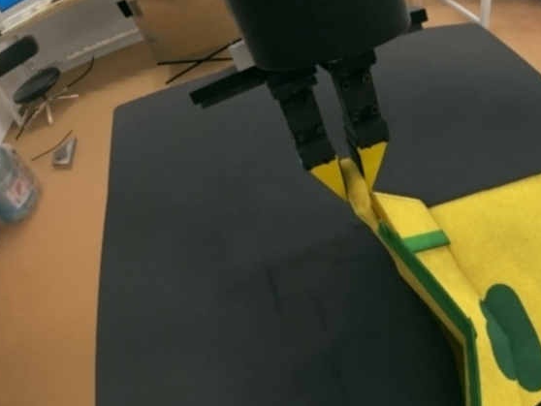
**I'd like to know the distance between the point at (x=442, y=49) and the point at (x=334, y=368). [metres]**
0.533 m

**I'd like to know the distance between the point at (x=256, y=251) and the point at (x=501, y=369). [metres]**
0.243 m

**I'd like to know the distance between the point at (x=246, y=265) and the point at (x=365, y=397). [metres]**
0.163 m

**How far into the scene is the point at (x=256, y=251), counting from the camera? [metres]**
0.356 m

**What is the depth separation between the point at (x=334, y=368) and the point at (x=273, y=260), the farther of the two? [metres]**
0.076 m

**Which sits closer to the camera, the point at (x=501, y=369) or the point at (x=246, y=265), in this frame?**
the point at (x=501, y=369)

